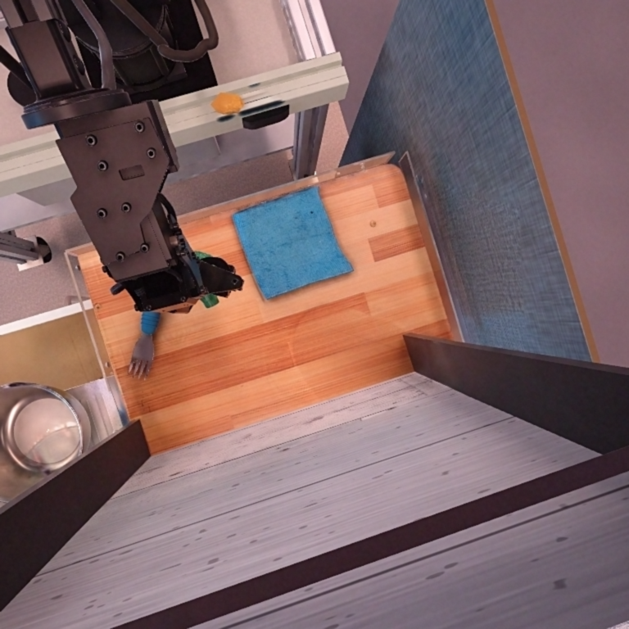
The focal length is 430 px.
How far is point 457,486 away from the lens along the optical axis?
21.9 cm

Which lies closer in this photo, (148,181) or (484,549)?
(484,549)

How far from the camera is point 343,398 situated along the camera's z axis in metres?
0.491

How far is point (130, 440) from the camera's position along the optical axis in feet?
1.496

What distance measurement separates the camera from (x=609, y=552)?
145mm

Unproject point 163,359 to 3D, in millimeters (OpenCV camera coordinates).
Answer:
(-177, 53, 498)

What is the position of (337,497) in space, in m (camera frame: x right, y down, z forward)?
(0.014, 0.106, 0.247)

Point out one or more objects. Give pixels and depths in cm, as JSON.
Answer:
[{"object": "fork", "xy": [150, 322], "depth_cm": 48.3}, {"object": "blue cloth", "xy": [280, 258], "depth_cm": 50.0}]

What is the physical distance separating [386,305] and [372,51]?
2.736 feet

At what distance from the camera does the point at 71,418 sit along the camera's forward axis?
0.469 meters

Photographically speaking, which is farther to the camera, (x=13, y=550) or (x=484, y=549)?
(x=13, y=550)

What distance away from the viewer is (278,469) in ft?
1.058

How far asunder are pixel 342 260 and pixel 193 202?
63.8 cm

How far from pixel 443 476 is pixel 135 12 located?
465 mm

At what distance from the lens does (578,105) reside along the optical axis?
1087 mm

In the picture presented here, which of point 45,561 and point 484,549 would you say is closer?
point 484,549

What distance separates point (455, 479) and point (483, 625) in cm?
9.8

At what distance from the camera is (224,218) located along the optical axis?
0.504 meters
